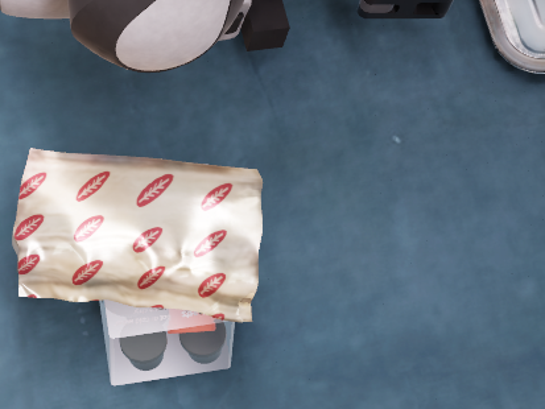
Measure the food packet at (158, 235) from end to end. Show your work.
Real span ≈ 14.8 cm
Endpoints: (15, 220), (258, 247)
Apparent span = √((258 - 15)² + (247 - 220)²) = 244 px
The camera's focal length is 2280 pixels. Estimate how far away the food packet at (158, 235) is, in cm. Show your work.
Distance from the camera = focal length × real span / apparent span = 2280 × 14.8 / 244 = 138.3 cm
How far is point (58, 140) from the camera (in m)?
1.528
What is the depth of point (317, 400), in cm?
144.6
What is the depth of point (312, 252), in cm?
149.1
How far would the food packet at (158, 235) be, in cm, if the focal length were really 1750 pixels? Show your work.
Distance from the camera = focal length × real span / apparent span = 1750 × 14.8 / 244 = 106.1 cm
